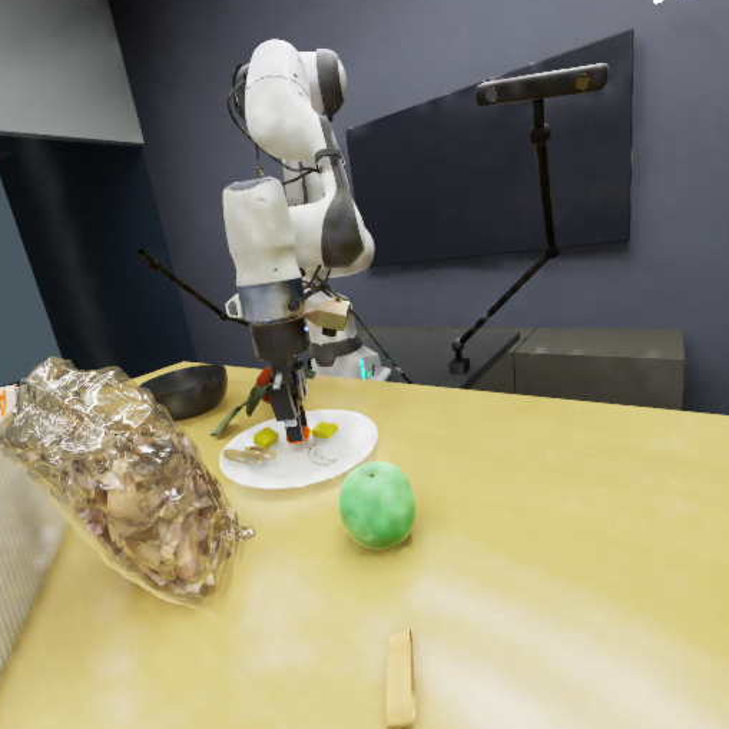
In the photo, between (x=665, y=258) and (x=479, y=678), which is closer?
(x=479, y=678)

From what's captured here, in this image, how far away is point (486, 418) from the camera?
62.2 cm

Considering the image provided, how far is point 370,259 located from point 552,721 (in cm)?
76.9

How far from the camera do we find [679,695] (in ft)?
0.84

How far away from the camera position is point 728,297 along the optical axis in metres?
1.70

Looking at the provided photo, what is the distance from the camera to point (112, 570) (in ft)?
1.37

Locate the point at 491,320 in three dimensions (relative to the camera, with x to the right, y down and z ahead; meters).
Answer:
(0.702, -0.254, 2.290)

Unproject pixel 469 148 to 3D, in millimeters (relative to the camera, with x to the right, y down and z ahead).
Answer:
(514, -1073, 2000)

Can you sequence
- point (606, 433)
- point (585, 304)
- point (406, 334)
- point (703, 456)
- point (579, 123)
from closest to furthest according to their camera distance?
point (703, 456) < point (606, 433) < point (406, 334) < point (579, 123) < point (585, 304)

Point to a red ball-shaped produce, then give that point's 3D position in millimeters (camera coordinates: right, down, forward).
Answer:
(264, 378), at (-186, 24, 759)

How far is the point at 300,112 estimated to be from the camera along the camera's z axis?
619 mm

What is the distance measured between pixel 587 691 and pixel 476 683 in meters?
0.07

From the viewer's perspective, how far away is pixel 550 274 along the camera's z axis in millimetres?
2044

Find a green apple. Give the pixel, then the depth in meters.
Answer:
(378, 501), 0.375 meters

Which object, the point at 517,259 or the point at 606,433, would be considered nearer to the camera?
the point at 606,433

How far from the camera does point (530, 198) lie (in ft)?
6.32

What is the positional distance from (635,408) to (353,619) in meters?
0.49

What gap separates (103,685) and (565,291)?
85.49 inches

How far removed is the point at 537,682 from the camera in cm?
27.1
